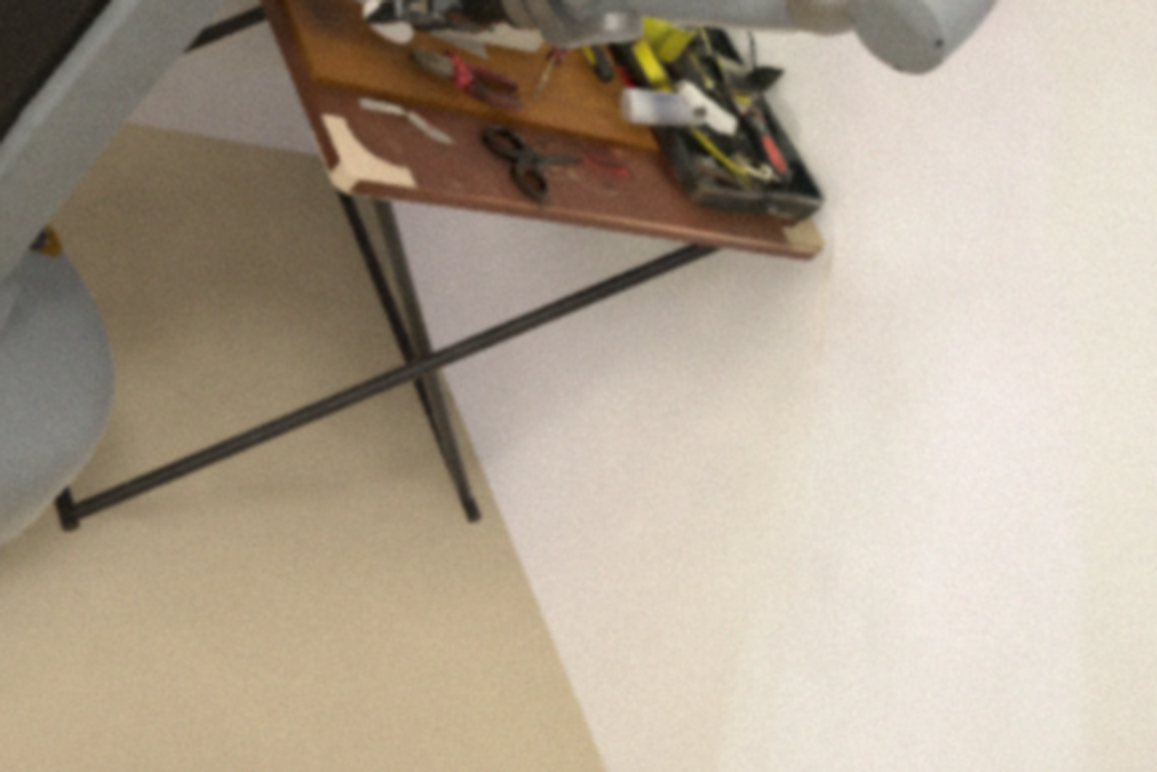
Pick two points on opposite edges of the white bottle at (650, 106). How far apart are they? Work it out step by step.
Real size ~ 8.7 cm
Edges: (620, 104), (691, 111)
Size in the image = sqrt((691 - 620)**2 + (111 - 104)**2) = 71 px
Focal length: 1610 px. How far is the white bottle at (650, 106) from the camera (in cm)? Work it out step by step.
Distance = focal length * real size / size in the image = 1610 * 8.7 / 71 = 197.3 cm
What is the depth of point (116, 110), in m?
1.54
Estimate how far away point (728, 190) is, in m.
1.92
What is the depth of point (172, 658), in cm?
199.0
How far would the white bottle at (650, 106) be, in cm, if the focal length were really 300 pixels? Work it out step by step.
Distance = focal length * real size / size in the image = 300 * 8.7 / 71 = 36.8 cm
